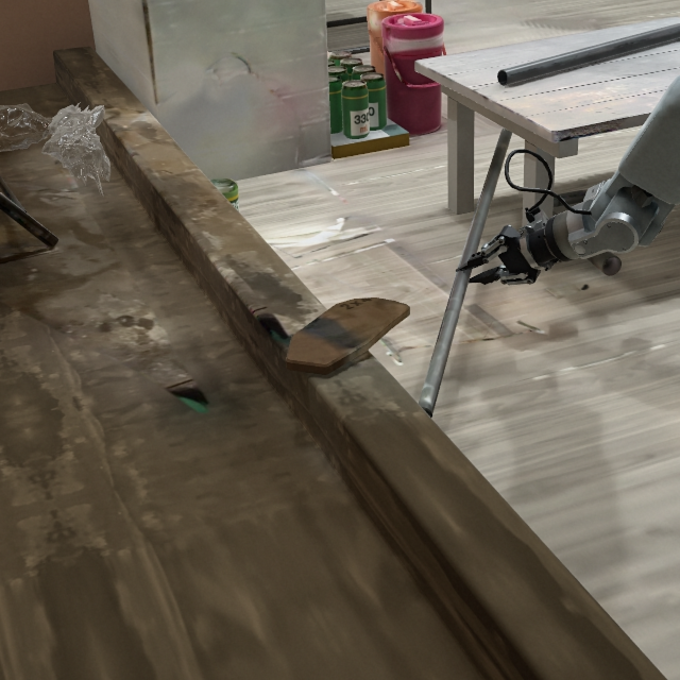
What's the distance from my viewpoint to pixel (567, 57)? 2.00 m
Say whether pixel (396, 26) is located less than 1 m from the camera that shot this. no
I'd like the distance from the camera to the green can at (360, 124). 2.50 m
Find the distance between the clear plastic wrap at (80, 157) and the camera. 2.13 m
